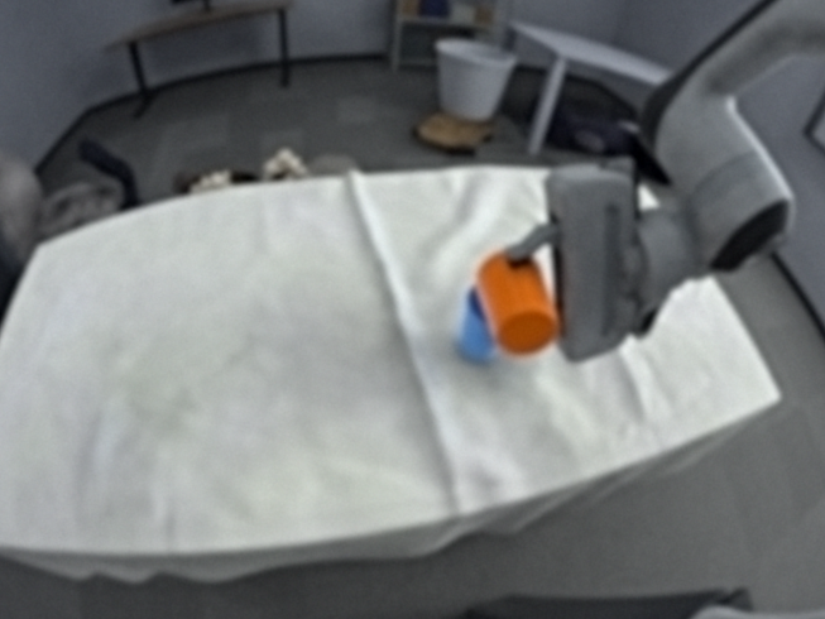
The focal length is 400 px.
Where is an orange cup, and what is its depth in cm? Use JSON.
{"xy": [524, 288], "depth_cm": 29.9}
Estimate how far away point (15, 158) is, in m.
0.56
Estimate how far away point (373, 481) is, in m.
0.38
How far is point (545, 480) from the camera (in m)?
0.40
